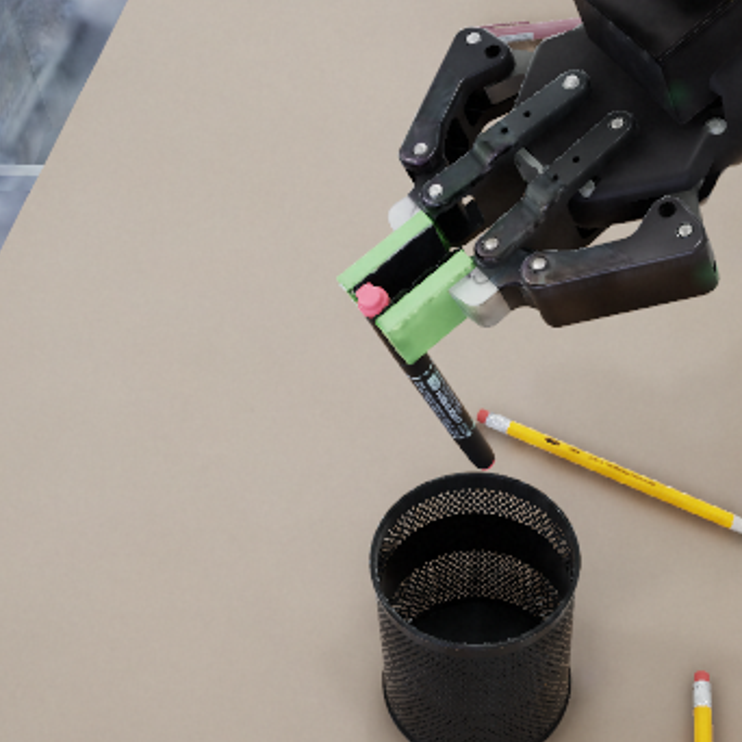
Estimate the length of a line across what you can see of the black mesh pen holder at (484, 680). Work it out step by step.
Actual span ≈ 7.7 cm
Edges: (377, 619), (572, 619)
Apparent span = 572 − 377 = 195 px
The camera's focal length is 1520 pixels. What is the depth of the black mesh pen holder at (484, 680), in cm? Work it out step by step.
Depth = focal length × actual span / apparent span = 1520 × 7.7 / 195 = 60.0 cm
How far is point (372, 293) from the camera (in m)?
0.49
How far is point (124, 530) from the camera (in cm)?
72.8
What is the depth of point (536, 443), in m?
0.75
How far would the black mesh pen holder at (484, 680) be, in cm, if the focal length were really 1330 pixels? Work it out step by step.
Depth = focal length × actual span / apparent span = 1330 × 7.7 / 195 = 52.5 cm
